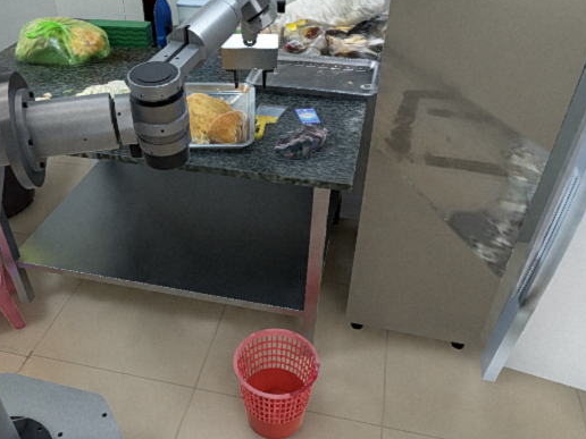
What's the z-distance of the green plastic bag near <51, 36> from the camera? I need it in m.
Answer: about 1.71 metres
Ranking the red plastic basket near <275, 391> and the tall metallic box near <443, 175> by distance from the camera, which comes out farther?
Answer: the red plastic basket
Camera distance of the large white plastic bag near <356, 7>? I need it in m.
Answer: about 1.81 metres
If I'm looking through this camera, how far away is the surface at <91, 283>? I need it in m.
Answer: about 2.08 metres
What distance separates the surface at <416, 273> from the camera? I need it in m.
Answer: about 1.68 metres
what's the real distance the large white plastic bag near <356, 7> to the green plastic bag near <51, 36>
I need it in m.
Answer: about 1.00 metres
Who's farther from the camera here, the surface at <424, 295> or the surface at <585, 13>?
Answer: the surface at <424, 295>
